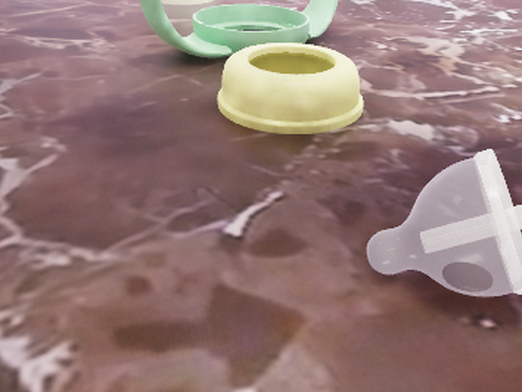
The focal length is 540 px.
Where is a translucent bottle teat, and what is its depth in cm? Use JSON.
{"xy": [449, 221], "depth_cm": 12.6}
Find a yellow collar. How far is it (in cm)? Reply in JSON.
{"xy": [289, 99], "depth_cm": 21.1}
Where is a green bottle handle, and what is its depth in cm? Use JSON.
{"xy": [291, 25], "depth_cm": 32.6}
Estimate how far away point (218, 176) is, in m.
0.185
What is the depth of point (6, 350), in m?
0.117
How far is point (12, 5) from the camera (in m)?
0.350
